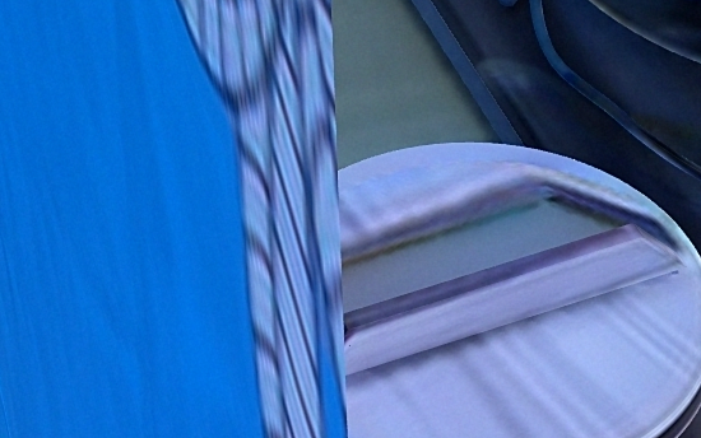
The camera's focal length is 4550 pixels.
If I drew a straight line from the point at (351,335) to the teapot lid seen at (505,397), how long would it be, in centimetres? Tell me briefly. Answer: roughly 3.4 cm
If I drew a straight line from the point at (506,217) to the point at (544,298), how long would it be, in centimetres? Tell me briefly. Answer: roughly 2.9 cm
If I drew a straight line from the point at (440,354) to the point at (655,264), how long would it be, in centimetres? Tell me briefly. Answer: roughly 5.0 cm
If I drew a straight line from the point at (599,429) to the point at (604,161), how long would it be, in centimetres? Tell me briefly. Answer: roughly 20.4 cm
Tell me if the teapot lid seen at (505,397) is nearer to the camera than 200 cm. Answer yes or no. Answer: yes
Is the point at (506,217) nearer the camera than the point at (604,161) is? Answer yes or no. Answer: yes
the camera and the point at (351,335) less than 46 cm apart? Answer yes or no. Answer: no
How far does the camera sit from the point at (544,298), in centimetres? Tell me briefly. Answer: That's 93.0 cm.
